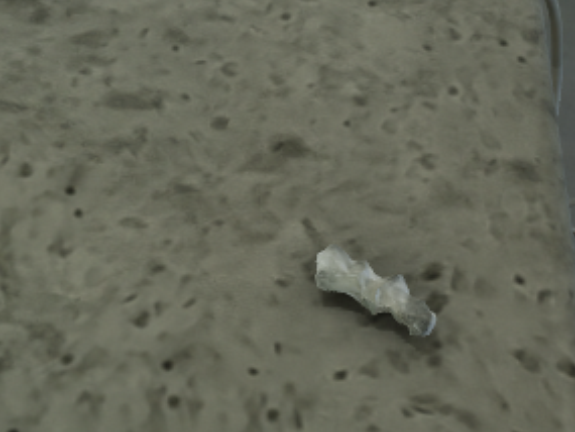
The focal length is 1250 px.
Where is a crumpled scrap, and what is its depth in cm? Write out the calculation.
Location: (356, 275)
Opposite edges: (316, 259), (435, 320)
Apparent size = sqrt((435 - 316)^2 + (320 - 259)^2) = 134 px
Real size: about 2.5 cm
Distance = focal length * real size / apparent size = 1250 * 2.5 / 134 = 23.3 cm
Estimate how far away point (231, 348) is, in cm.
23.5
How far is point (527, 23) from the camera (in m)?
0.28
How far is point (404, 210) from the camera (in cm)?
25.3
